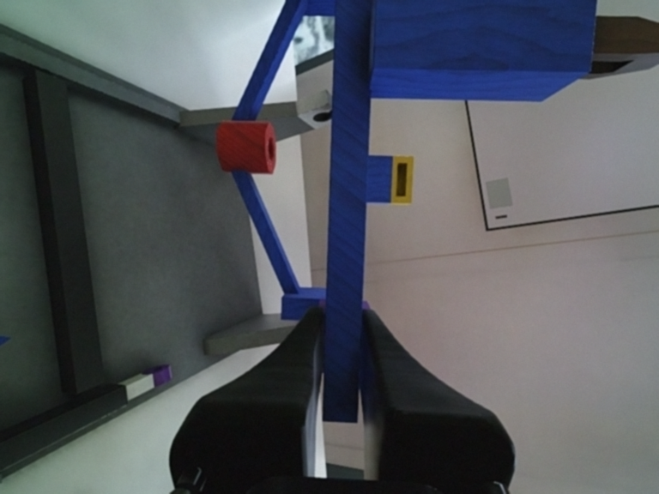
Depth order question: does the point at (263, 379) come after the point at (18, 382) going away from the camera?
Answer:
nope
How far is the point at (268, 74) from me, looking through this camera (inches)? Leave out the unit.
Answer:
7.9
Which is at less depth: the point at (99, 483) or the point at (475, 66)?
Answer:
point at (475, 66)
What depth would a depth sensor at the camera report for the point at (110, 406) (inches)? Leave out the unit.
Answer:
8.7
